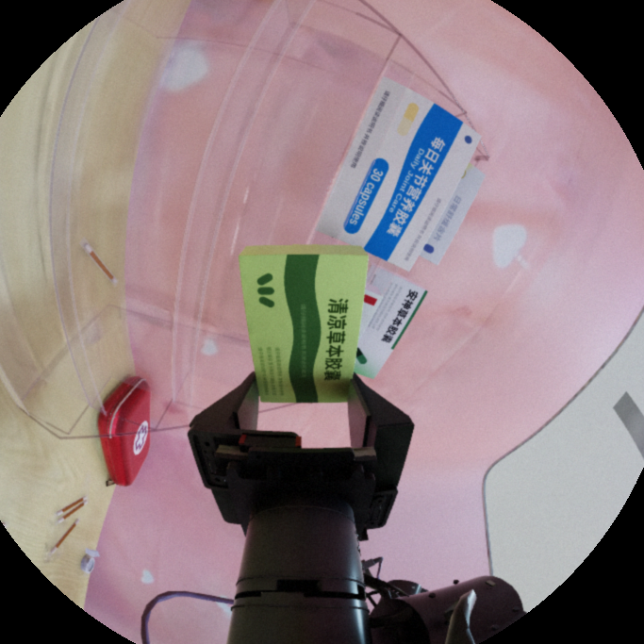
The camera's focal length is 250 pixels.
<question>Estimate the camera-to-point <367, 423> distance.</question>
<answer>13.8 centimetres</answer>
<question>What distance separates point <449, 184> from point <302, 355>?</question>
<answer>15.6 centimetres</answer>
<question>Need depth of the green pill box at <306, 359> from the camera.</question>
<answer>17.1 centimetres</answer>
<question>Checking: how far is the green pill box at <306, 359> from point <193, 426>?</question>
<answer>8.6 centimetres</answer>
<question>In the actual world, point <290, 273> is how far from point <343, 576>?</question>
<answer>14.8 centimetres</answer>
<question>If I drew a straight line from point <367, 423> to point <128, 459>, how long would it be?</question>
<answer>39.2 centimetres</answer>
